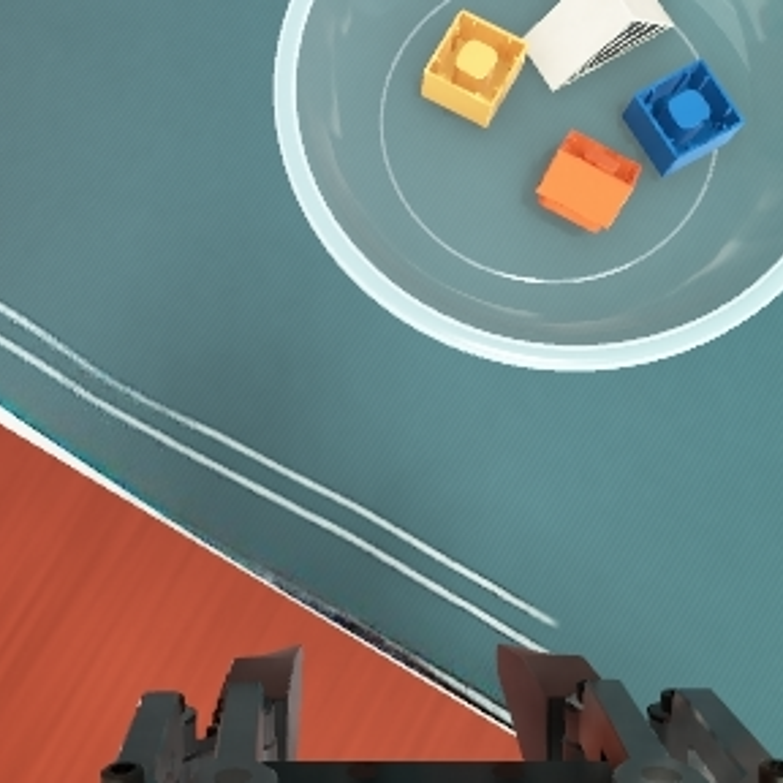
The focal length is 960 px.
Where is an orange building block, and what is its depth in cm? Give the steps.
Location: (599, 186)
Edges: (550, 163), (624, 203)
Apparent size = sqrt((624 - 550)**2 + (203 - 163)**2) = 84 px
Actual size ~ 3.2 cm
Depth = focal length * actual size / apparent size = 960 * 3.2 / 84 = 36.6 cm
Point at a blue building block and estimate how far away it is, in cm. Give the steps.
Location: (670, 140)
Edges: (658, 82), (706, 153)
Apparent size = sqrt((706 - 658)**2 + (153 - 82)**2) = 86 px
Actual size ~ 3.5 cm
Depth = focal length * actual size / apparent size = 960 * 3.5 / 86 = 39.1 cm
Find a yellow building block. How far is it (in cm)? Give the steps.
Location: (468, 66)
Edges: (452, 111), (494, 26)
Apparent size = sqrt((494 - 452)**2 + (111 - 26)**2) = 95 px
Actual size ~ 3.7 cm
Depth = focal length * actual size / apparent size = 960 * 3.7 / 95 = 37.4 cm
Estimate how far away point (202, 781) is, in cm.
11.7
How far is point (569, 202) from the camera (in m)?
0.377
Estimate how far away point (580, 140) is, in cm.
39.4
